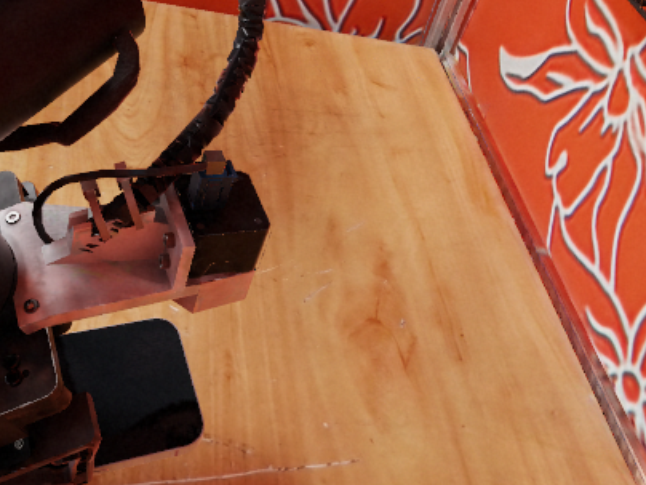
Input: Which is closest to the camera between the spot at pixel 75,101 and the spot at pixel 119,423? Tell me briefly.
Output: The spot at pixel 119,423, I think.
Input: How far into the scene is the spot at pixel 350,293, counting from the camera in millimetres? Answer in a sentence.
Output: It's roughly 574 millimeters from the lens.
Input: Identify the one closer to the camera: the spot at pixel 154,13 or the spot at pixel 469,389. Answer in a sentence.
Output: The spot at pixel 469,389 is nearer the lens.
Input: What distance separates the spot at pixel 51,285 from the camera in millimetres? Tell me briefly.
Output: Depth: 267 millimeters.
Input: The spot at pixel 115,106 is how far from the camera in millimetres? Answer in a sentence.
Output: I'd estimate 239 millimeters.
Input: What's the straight distance from the spot at pixel 119,423 over to the spot at pixel 115,106 in millimetres? Tell me briefly.
Output: Looks like 171 millimeters.
Input: How far are the spot at pixel 154,13 and the spot at pixel 75,101 from each other in millimetres? Answer in a sentence.
Output: That's roughly 187 millimeters.
